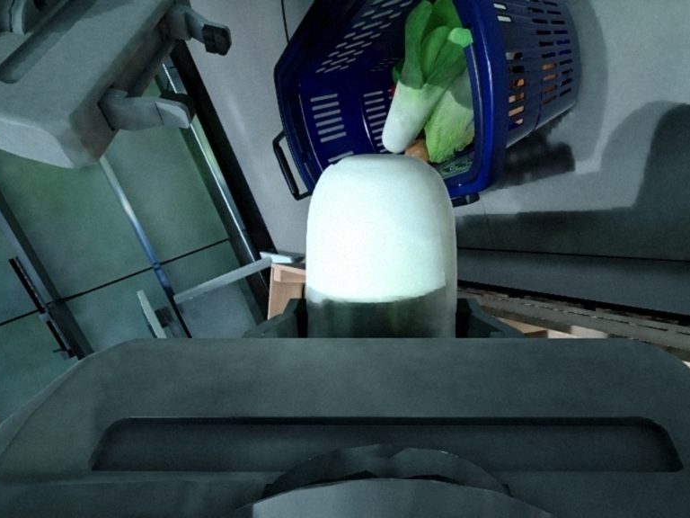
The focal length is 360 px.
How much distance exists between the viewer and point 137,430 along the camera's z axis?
0.331ft

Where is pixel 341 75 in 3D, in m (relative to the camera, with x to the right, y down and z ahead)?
(-0.001, -0.362, 0.710)

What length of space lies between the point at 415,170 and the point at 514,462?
9.9 centimetres

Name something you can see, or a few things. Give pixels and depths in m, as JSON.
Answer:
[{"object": "blue basket", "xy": [322, 31], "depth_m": 0.533}]

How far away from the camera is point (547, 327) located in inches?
9.30

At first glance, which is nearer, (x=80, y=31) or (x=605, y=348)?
(x=605, y=348)

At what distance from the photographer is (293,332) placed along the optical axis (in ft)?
0.543

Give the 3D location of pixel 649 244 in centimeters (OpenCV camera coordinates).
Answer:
(54.0, -2.6, 57.9)

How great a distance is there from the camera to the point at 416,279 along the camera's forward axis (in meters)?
0.134

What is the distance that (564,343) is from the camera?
11.8 cm

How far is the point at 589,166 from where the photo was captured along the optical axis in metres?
0.611

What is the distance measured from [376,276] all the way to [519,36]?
17.52 inches

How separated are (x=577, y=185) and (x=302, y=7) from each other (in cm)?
94.9

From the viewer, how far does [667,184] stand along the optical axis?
0.526 meters

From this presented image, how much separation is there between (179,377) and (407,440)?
71 mm

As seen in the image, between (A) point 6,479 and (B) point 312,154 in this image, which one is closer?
(A) point 6,479

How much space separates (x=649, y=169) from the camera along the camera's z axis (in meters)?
0.539

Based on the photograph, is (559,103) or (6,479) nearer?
(6,479)
